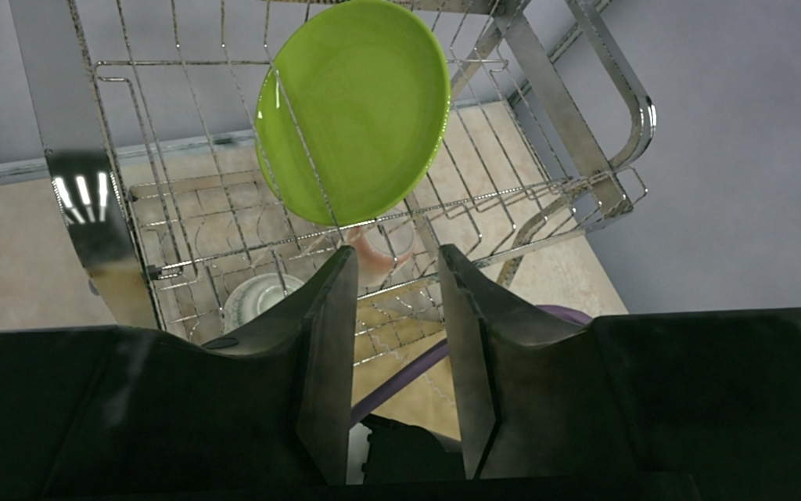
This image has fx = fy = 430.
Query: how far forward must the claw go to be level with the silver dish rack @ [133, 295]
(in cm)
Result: 2.6 centimeters along the approach axis.
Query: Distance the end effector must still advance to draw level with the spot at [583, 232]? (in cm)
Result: Roughly 12.4 centimeters ahead of the tips.
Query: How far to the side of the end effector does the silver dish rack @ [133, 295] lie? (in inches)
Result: It comes to 5.2 inches left.
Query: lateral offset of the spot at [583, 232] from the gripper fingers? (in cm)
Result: Roughly 15.3 centimeters right.
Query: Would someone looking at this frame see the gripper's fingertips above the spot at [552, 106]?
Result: No.
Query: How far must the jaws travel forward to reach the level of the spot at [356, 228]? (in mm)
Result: Close to 238 millimeters.
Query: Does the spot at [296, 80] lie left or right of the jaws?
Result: The answer is left.
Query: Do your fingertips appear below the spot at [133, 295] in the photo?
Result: No.
